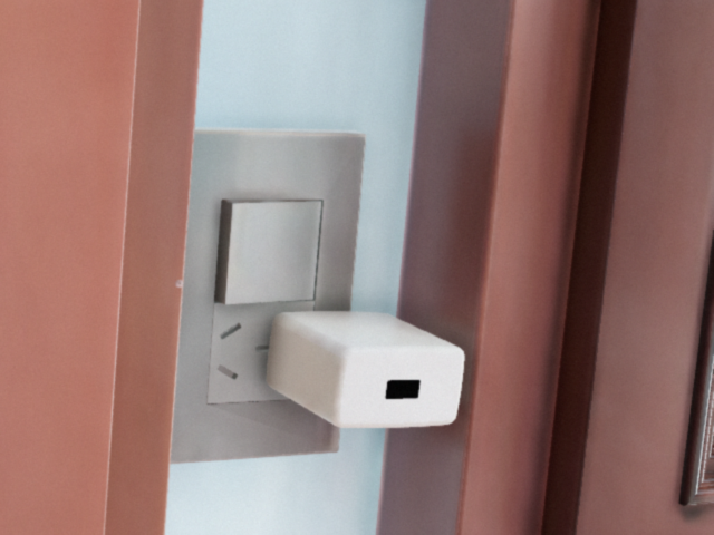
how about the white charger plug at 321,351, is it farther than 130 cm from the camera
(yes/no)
No
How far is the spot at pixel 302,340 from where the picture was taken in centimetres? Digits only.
68.0
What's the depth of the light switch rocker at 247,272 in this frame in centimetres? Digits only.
68.7
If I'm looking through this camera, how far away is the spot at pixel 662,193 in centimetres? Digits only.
68.7
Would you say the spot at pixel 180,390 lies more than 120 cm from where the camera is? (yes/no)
No
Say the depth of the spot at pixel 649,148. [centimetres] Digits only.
68.0
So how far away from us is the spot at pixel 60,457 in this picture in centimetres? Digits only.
60.4
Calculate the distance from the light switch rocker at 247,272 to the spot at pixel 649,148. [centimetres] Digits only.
14.5
